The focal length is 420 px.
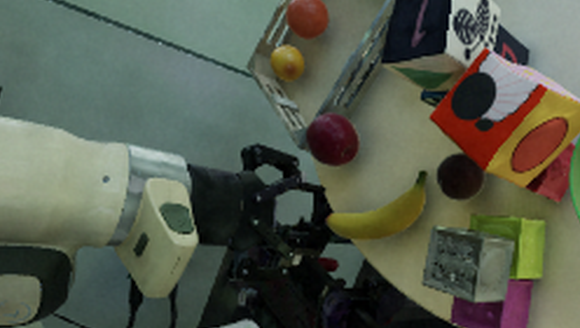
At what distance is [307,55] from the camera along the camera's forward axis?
79.0 centimetres

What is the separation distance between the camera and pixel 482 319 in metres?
0.365

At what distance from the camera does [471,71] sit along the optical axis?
1.099 ft

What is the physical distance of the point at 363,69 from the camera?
61.3cm

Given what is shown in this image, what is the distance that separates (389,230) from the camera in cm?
51.3

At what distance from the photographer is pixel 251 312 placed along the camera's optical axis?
0.793 m

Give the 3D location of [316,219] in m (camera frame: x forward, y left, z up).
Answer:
(0.833, -0.063, -0.109)

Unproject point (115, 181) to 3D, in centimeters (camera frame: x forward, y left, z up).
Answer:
(35.4, 12.5, -1.5)

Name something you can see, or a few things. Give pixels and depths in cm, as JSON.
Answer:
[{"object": "gray block", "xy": [464, 254], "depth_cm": 33.3}, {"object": "patterned cube", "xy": [443, 8], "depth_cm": 34.0}, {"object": "multicoloured cube", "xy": [499, 115], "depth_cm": 30.3}, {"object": "yellow banana", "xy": [394, 212], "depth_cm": 50.3}]

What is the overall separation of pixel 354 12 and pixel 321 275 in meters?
0.436

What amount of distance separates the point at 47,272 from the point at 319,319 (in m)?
0.387

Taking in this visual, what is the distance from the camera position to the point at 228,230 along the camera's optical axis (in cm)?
41.3

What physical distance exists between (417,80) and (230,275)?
10.70 inches

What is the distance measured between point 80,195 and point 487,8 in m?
0.368

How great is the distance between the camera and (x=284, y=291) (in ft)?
2.464
